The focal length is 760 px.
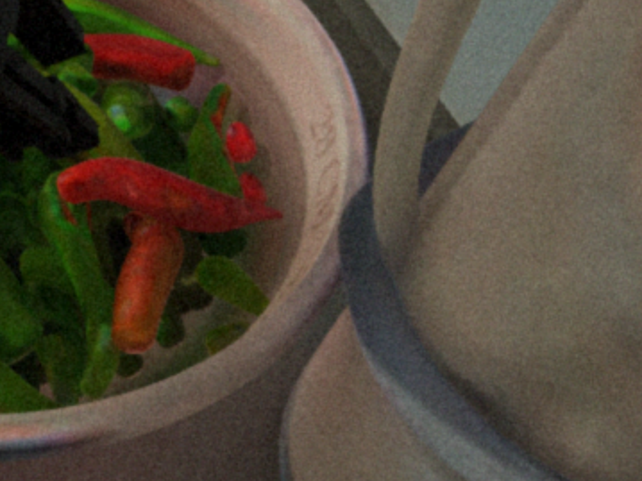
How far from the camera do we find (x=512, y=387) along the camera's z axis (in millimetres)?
177

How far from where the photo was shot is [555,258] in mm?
158

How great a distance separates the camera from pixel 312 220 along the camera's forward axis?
306mm

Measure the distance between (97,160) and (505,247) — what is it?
173 mm

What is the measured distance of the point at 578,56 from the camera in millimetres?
154

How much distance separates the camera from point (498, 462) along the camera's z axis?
179mm

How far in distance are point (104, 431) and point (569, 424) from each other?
4.79 inches

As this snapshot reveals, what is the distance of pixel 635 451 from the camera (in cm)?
16.0

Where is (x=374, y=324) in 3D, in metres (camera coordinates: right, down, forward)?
(0.014, 0.023, 0.207)

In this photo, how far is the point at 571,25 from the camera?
161 millimetres

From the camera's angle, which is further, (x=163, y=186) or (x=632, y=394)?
(x=163, y=186)

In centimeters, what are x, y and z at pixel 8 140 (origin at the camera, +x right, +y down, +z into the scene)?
(-8.8, -2.8, 20.6)

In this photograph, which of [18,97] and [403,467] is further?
[403,467]

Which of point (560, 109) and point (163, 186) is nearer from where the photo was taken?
point (560, 109)

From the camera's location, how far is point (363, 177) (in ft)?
0.965

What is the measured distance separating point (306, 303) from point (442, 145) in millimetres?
70

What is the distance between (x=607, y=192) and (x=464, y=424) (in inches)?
2.75
